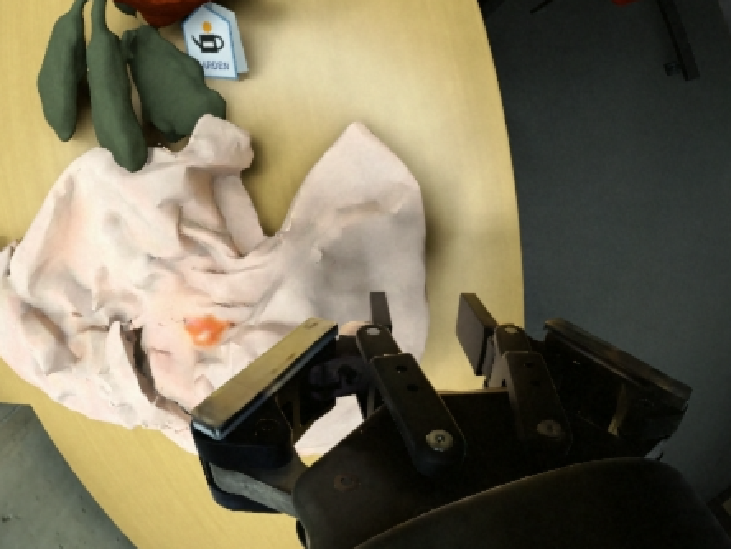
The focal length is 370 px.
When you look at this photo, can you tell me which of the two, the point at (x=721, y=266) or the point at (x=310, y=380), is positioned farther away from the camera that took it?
point at (x=721, y=266)
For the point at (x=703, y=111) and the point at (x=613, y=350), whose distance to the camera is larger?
point at (x=703, y=111)
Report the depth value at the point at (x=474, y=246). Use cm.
21
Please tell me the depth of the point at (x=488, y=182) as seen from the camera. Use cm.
20
